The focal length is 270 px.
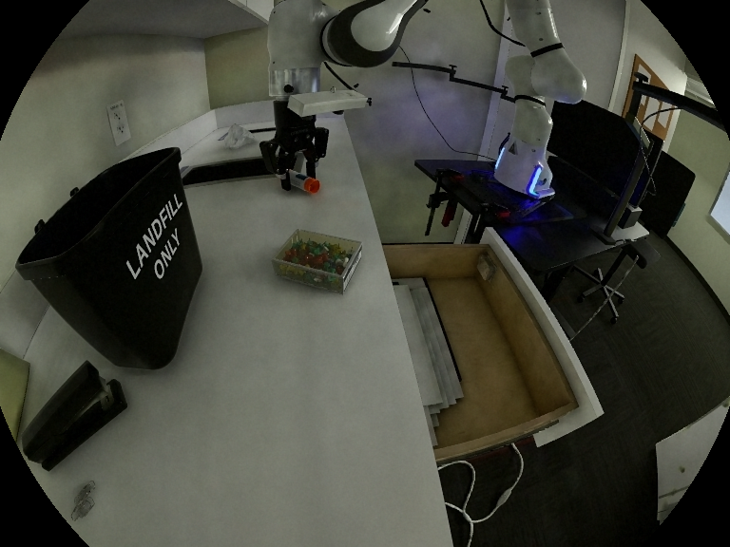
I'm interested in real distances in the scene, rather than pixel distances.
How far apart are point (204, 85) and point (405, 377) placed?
1.326m

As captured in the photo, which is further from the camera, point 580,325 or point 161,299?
point 580,325

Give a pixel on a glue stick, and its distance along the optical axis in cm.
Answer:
(303, 182), 46.3 cm

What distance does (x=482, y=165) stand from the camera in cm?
90.4

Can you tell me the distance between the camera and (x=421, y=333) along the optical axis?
41.6 centimetres

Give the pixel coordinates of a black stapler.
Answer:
[104, 405]

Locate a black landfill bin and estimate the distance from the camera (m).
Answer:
[143, 225], 0.161 m

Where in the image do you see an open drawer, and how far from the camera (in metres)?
(524, 358), 0.389 metres

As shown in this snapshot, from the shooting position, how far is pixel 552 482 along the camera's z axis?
69.3 centimetres

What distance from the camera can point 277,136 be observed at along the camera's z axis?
40.3cm

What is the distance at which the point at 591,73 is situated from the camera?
854 millimetres

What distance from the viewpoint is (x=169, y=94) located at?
1.950ft

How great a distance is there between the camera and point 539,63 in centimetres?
38.7

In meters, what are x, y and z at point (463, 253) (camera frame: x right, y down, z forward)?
(0.198, -0.041, 0.512)

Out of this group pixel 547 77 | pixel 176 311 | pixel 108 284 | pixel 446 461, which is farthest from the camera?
pixel 547 77

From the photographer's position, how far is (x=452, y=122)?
3.720 feet

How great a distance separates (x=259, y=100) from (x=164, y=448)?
1266 millimetres

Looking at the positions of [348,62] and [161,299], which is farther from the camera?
[348,62]

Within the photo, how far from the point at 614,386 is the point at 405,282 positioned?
1.604 m

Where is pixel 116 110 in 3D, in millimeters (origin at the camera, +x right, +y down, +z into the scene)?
(-625, -410, 370)

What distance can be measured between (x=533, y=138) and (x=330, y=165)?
52.7 cm
